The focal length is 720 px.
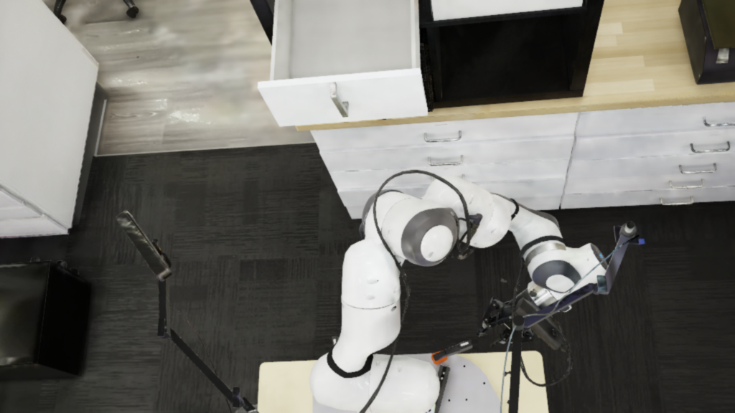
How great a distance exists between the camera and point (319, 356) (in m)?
2.668

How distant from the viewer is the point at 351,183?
2.434 m

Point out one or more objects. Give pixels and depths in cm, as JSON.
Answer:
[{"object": "counter drawer", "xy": [374, 160], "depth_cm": 226.7}]

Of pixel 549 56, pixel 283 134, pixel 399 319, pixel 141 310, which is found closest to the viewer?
pixel 399 319

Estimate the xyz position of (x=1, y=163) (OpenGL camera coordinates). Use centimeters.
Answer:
(-127.7, 15.2, -252.5)

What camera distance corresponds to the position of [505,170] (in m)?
2.317

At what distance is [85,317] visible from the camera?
112.28 inches

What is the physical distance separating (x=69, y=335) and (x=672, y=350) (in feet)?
7.175

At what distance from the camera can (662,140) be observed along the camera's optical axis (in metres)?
2.103

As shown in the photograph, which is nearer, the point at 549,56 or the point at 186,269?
the point at 549,56

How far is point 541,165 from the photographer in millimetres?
2279

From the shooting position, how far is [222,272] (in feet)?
9.376

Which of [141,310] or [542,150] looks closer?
[542,150]

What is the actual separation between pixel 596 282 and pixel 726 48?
71.0 centimetres

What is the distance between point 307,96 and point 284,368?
76.7 cm

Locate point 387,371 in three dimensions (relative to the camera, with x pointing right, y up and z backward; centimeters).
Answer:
(3.7, -30.8, -135.0)

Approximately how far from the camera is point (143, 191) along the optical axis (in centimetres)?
305.9

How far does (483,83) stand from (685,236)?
115.7 cm
